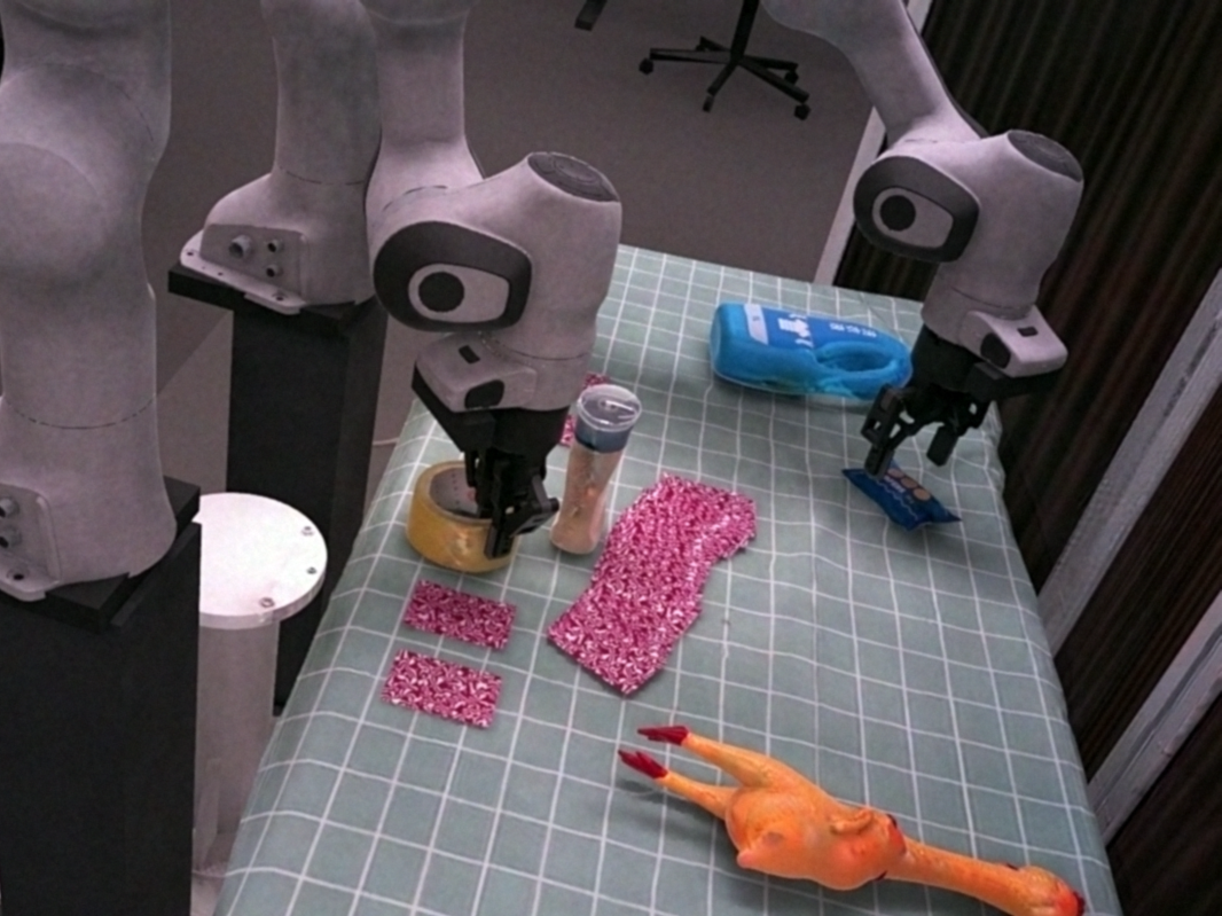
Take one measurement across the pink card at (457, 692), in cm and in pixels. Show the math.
Real span ≈ 8.6 cm
Edge pixels: (389, 674), (496, 703)
Span in pixels = √((496 − 389)² + (703 − 674)²) = 111 px
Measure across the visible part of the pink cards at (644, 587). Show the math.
Real span ≈ 8.9 cm
Edge pixels: (609, 567), (695, 617)
Span in pixels = √((695 − 609)² + (617 − 567)²) = 99 px
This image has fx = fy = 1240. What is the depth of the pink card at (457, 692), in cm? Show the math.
Depth = focal length × real span / span in pixels = 1240 × 8.6 / 111 = 96.1 cm
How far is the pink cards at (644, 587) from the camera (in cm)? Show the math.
Depth = focal length × real span / span in pixels = 1240 × 8.9 / 99 = 111.5 cm
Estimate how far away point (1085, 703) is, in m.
1.458
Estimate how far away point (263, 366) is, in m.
1.427
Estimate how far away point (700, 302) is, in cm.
157.1
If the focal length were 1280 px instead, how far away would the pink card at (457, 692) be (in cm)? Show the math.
Depth = focal length × real span / span in pixels = 1280 × 8.6 / 111 = 99.2 cm
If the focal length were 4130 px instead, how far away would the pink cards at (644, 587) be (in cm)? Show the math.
Depth = focal length × real span / span in pixels = 4130 × 8.9 / 99 = 371.3 cm
